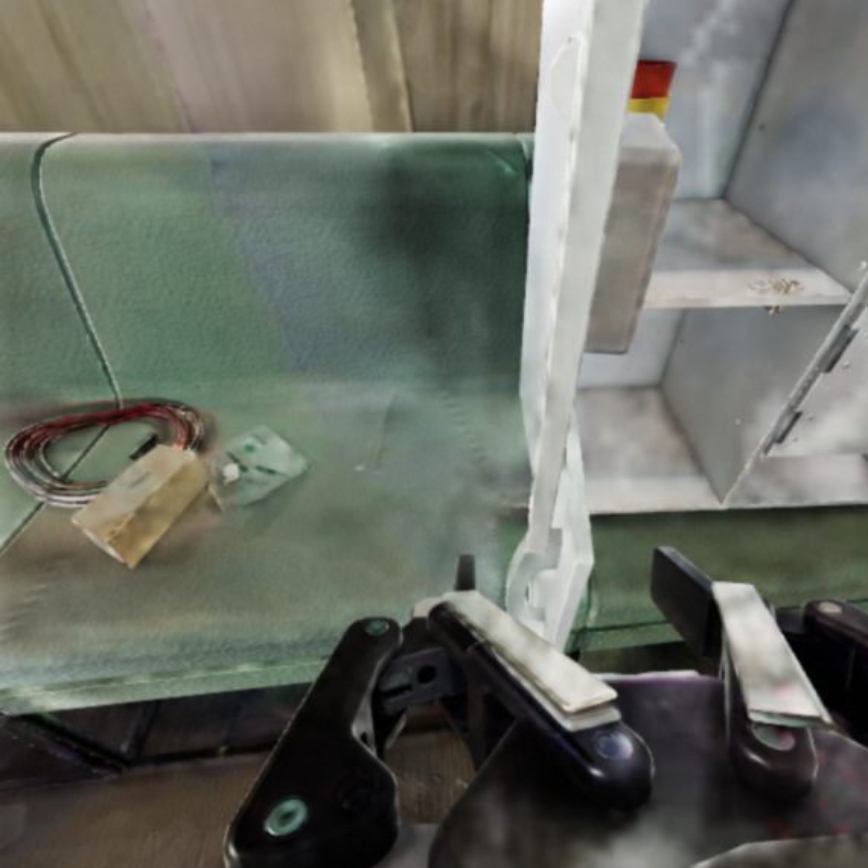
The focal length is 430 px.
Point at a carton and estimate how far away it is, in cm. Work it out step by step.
Position in the image: (165, 494)
Opposite edges: (122, 475), (170, 523)
Span in pixels = sqrt((170 - 122)^2 + (523 - 475)^2) = 68 px
Physical span ≈ 9.2 cm
Distance = focal length * physical span / span in pixels = 430 * 9.2 / 68 = 58.2 cm
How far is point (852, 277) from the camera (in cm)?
37.1
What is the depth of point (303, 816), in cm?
6.2
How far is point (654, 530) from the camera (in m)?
0.600
